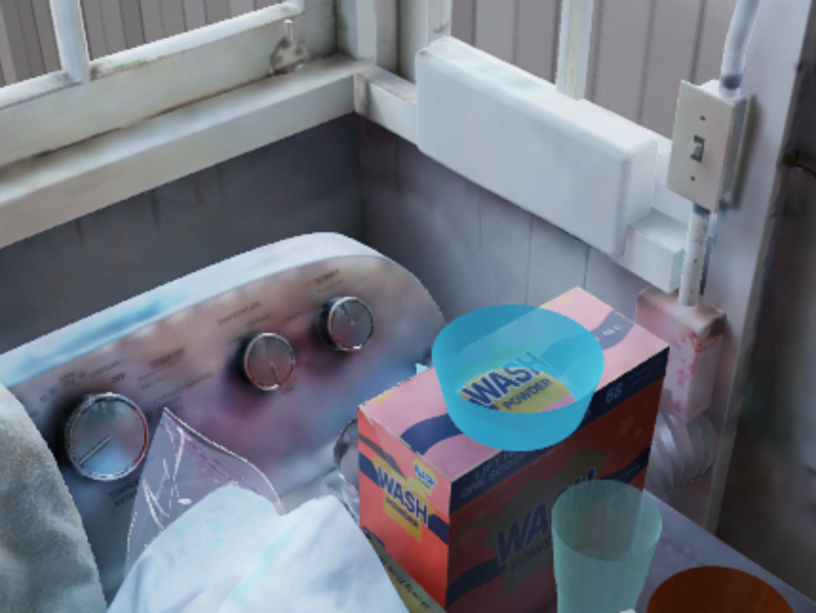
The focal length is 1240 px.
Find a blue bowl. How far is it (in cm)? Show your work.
Position in the image: (472, 343)
Edge pixels: (437, 377), (600, 377)
Apparent size = 600 - 437 = 163 px
Physical size: about 11.4 cm
Depth = focal length * physical size / apparent size = 1240 * 11.4 / 163 = 86.7 cm
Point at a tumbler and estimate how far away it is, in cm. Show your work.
Position in the image: (586, 547)
Edge pixels: (553, 560), (654, 555)
Apparent size = sqrt((654 - 553)^2 + (560 - 555)^2) = 101 px
Physical size: about 7.4 cm
Depth = focal length * physical size / apparent size = 1240 * 7.4 / 101 = 90.9 cm
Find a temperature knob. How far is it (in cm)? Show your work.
Position in the image: (257, 351)
Edge pixels: (234, 361), (294, 361)
Apparent size = 294 - 234 = 60 px
Physical size: about 5.0 cm
Depth = focal length * physical size / apparent size = 1240 * 5.0 / 60 = 103.3 cm
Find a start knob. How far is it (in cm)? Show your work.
Position in the image: (356, 326)
Edge pixels: (315, 323), (374, 323)
Apparent size = 374 - 315 = 59 px
Physical size: about 5.2 cm
Depth = focal length * physical size / apparent size = 1240 * 5.2 / 59 = 109.3 cm
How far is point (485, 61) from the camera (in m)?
1.237
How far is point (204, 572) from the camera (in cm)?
92.9
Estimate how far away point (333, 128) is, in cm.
140.3
